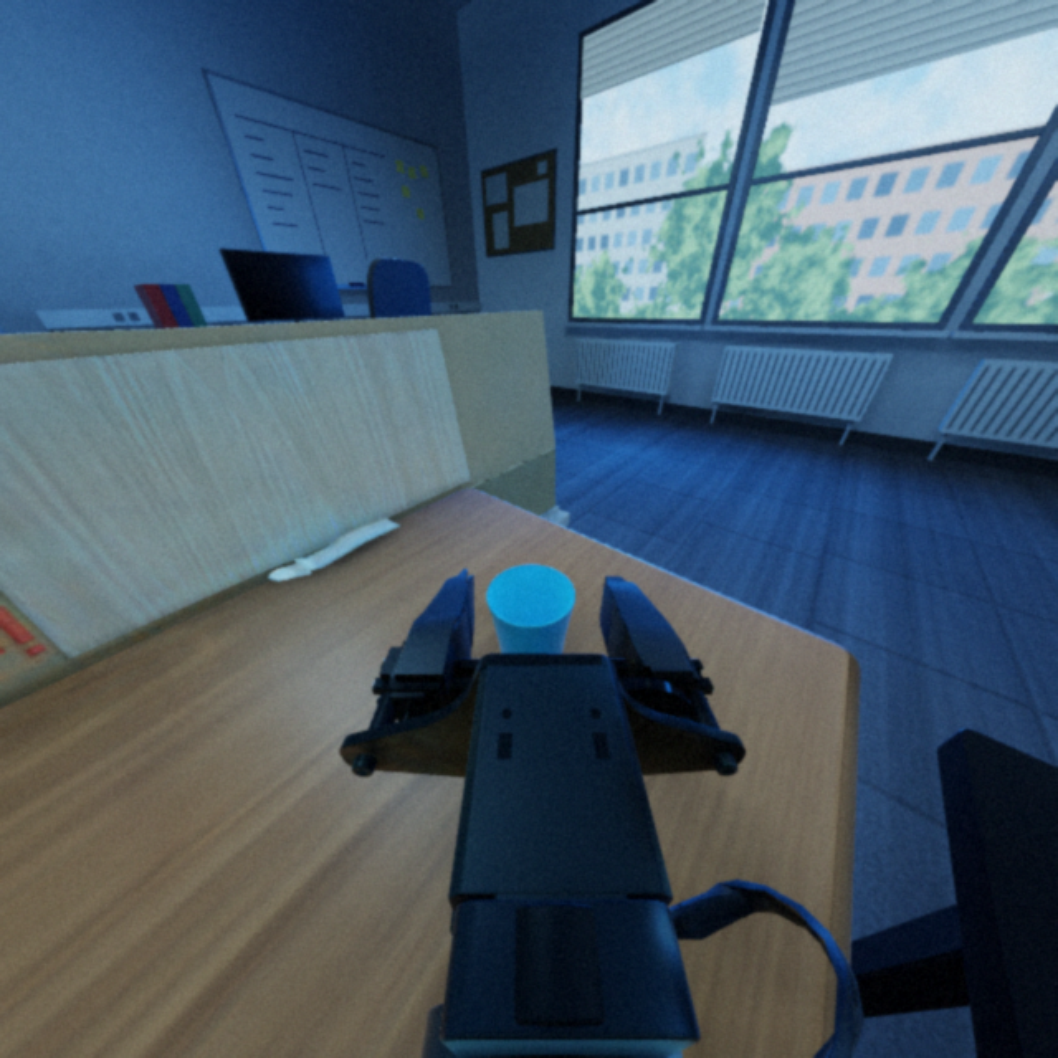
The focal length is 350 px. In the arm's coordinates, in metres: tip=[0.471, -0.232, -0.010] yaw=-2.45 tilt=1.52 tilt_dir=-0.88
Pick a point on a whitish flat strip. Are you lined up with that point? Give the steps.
Whitish flat strip: at (339, 548)
Going straight down, the gripper lands at: (537, 641)
Gap right in the image: about -0.162 m
Gap up in the image: about 0.126 m
Image right, in the arm's axes = (cos(yaw), sin(yaw)) = (cos(-2.45), sin(-2.45)) = (-0.770, -0.638)
Image up, in the arm's axes = (-sin(yaw), cos(yaw)) = (0.638, -0.770)
Move = gap right * image right + gap up * image up = -0.162 * (-0.770, -0.638) + 0.126 * (0.638, -0.770) = (0.205, 0.006) m
Target = tip + move = (0.471, -0.232) + (0.205, 0.006) = (0.676, -0.226) m
Distance to move = sqrt(0.205^2 + 0.006^2) = 0.205 m
Lined up (within 0.02 m)? 0.205 >= 0.02, so no
